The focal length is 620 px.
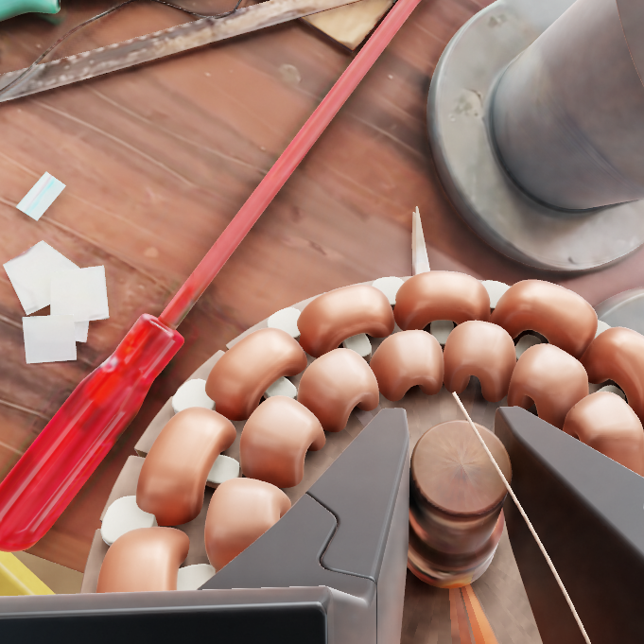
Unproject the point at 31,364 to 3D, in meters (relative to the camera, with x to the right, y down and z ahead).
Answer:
(-0.119, 0.016, 0.286)

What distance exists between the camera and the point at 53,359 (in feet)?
0.935

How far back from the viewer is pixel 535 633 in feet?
0.347

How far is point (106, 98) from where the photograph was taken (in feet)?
0.931

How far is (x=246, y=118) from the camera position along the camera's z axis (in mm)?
292

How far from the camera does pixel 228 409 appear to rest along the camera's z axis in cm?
13.3

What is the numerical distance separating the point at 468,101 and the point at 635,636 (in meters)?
0.274

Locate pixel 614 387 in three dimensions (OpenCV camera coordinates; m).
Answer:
(0.063, 0.014, 0.128)

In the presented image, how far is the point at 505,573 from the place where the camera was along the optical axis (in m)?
0.112

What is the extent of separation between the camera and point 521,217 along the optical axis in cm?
29.8

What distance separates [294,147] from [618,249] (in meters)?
0.174

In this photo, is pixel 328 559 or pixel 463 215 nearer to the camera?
pixel 328 559

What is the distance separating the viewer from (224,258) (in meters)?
0.280

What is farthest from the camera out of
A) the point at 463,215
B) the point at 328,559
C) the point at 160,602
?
the point at 463,215

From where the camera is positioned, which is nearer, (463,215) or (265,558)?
(265,558)

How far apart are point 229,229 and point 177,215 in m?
0.028

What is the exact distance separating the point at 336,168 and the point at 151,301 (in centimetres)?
10.4
